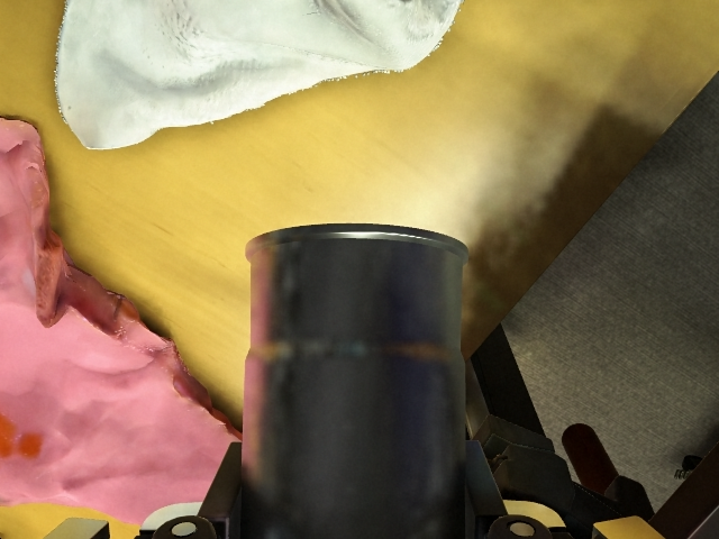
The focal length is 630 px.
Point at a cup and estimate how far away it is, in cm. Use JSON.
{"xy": [363, 400], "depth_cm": 13.2}
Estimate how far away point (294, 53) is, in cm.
29.4
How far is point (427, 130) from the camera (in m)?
0.327
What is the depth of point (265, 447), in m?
0.137
